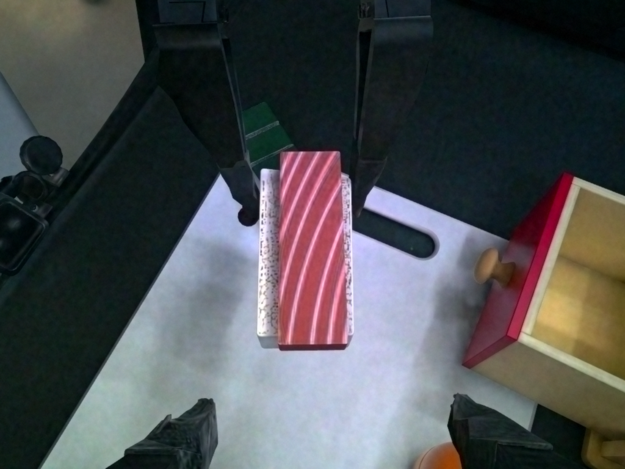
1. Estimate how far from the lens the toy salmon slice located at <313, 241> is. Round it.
0.18 m
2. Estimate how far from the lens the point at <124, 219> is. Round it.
0.40 m
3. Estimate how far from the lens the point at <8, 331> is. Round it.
0.36 m
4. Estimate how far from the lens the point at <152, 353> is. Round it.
0.35 m
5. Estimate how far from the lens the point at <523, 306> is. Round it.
0.27 m
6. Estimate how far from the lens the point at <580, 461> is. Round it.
0.33 m
